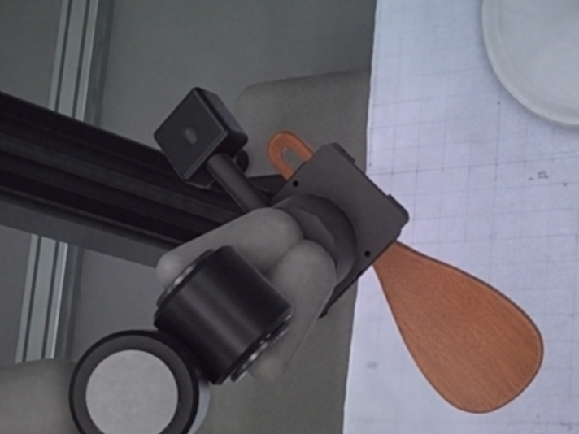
Ranking the surface at [224, 67] and the brown wooden rice paddle at [460, 359] by depth, the farther comes out as the surface at [224, 67].
In the real scene, the brown wooden rice paddle at [460, 359] and the surface at [272, 417] are separated by 0.9 m, point to point.
In camera coordinates, the surface at [554, 209] has a depth of 1.1 m.
The distance from the camera to the surface at [84, 340] is 2.3 m.
The actual distance between the surface at [84, 340] and the surface at [157, 117] is close to 0.4 m.
